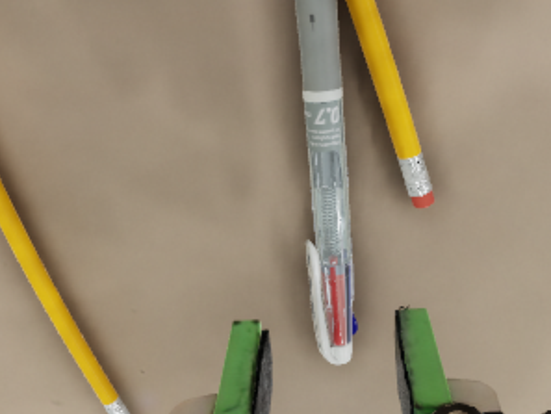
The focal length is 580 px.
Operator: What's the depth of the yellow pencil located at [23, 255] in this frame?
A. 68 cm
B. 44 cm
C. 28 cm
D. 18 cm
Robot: D
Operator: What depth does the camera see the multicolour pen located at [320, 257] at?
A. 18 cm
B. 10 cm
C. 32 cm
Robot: A
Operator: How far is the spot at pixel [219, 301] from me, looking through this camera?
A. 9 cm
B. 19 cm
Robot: B
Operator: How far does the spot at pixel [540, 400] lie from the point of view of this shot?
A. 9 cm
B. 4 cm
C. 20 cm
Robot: C
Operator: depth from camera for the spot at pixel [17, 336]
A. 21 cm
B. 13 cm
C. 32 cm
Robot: A
